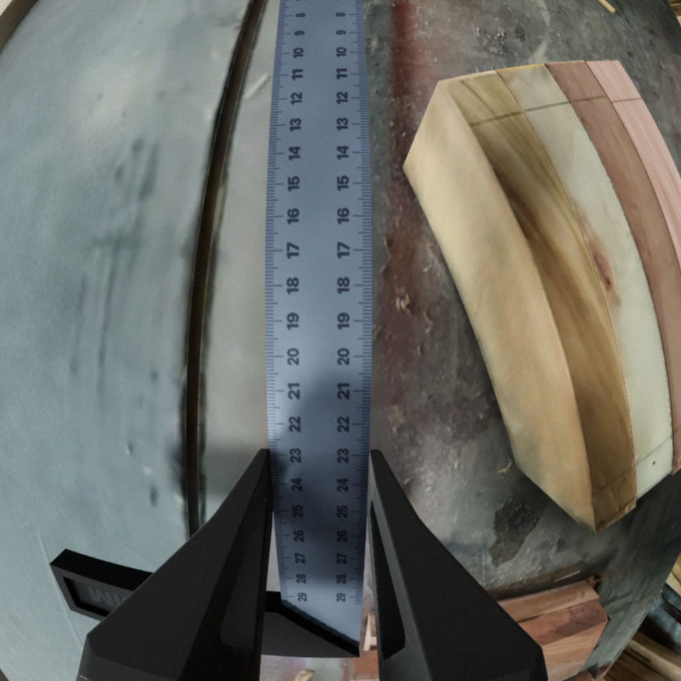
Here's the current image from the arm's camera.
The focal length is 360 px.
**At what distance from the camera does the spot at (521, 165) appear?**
9.6 cm.

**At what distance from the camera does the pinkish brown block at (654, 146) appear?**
9.4 cm.

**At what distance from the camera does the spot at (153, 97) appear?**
17.0 cm.

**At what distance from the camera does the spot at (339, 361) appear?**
10.2 cm.

